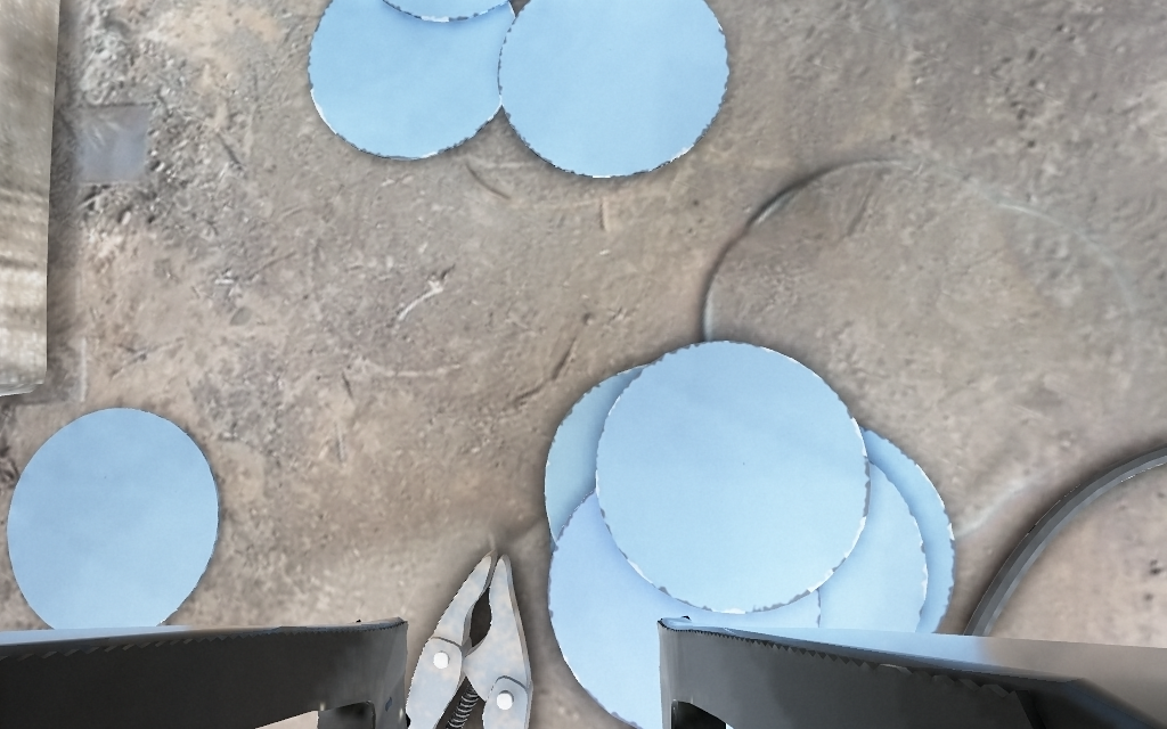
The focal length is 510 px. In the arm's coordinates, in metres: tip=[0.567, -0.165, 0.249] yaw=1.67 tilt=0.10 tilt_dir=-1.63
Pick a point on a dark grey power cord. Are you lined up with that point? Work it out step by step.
Dark grey power cord: at (1129, 468)
Spot straight below the gripper: (598, 502)
Error right in the image: about 0.224 m
Error up in the image: about 0.017 m
Image right, in the arm's axes = (cos(yaw), sin(yaw)) = (cos(1.67), sin(1.67)) = (-0.099, 0.995)
Image up, in the arm's axes = (-sin(yaw), cos(yaw)) = (-0.995, -0.099)
Move = error right * image right + error up * image up = 0.224 * (-0.099, 0.995) + 0.017 * (-0.995, -0.099) = (-0.039, 0.221) m
Target = tip + move = (0.567, -0.165) + (-0.039, 0.221) = (0.528, 0.056) m
Distance to move = sqrt((-0.039)^2 + 0.221^2) = 0.224 m
Lined up (within 0.02 m)? 0.224 >= 0.02, so no
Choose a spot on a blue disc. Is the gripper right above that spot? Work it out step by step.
Blue disc: at (565, 106)
Spot straight below the gripper: (598, 502)
Error right in the image: about -0.017 m
Error up in the image: about 0.197 m
Image right, in the arm's axes = (cos(yaw), sin(yaw)) = (cos(1.67), sin(1.67)) = (-0.099, 0.995)
Image up, in the arm's axes = (-sin(yaw), cos(yaw)) = (-0.995, -0.099)
Move = error right * image right + error up * image up = -0.017 * (-0.099, 0.995) + 0.197 * (-0.995, -0.099) = (-0.194, -0.036) m
Target = tip + move = (0.567, -0.165) + (-0.194, -0.036) = (0.373, -0.201) m
Distance to move = sqrt((-0.194)^2 + (-0.036)^2) = 0.197 m
Lined up (within 0.02 m)? 0.197 >= 0.02, so no
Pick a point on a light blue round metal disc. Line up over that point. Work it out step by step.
Light blue round metal disc: at (141, 530)
Spot straight below the gripper: (598, 502)
Error right in the image: about -0.233 m
Error up in the image: about -0.019 m
Image right, in the arm's axes = (cos(yaw), sin(yaw)) = (cos(1.67), sin(1.67)) = (-0.099, 0.995)
Image up, in the arm's axes = (-sin(yaw), cos(yaw)) = (-0.995, -0.099)
Move = error right * image right + error up * image up = -0.233 * (-0.099, 0.995) + (-0.019) * (-0.995, -0.099) = (0.042, -0.230) m
Target = tip + move = (0.567, -0.165) + (0.042, -0.230) = (0.609, -0.395) m
Distance to move = sqrt(0.042^2 + (-0.230)^2) = 0.234 m
Lined up before the move (within 0.02 m)? 0.234 >= 0.02, so no
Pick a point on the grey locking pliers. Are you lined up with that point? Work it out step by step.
Grey locking pliers: at (509, 694)
Spot straight below the gripper: (598, 502)
Error right in the image: about -0.038 m
Error up in the image: about -0.081 m
Image right, in the arm's axes = (cos(yaw), sin(yaw)) = (cos(1.67), sin(1.67)) = (-0.099, 0.995)
Image up, in the arm's axes = (-sin(yaw), cos(yaw)) = (-0.995, -0.099)
Move = error right * image right + error up * image up = -0.038 * (-0.099, 0.995) + (-0.081) * (-0.995, -0.099) = (0.084, -0.030) m
Target = tip + move = (0.567, -0.165) + (0.084, -0.030) = (0.651, -0.195) m
Distance to move = sqrt(0.084^2 + (-0.030)^2) = 0.089 m
Lined up (within 0.02 m)? 0.089 >= 0.02, so no
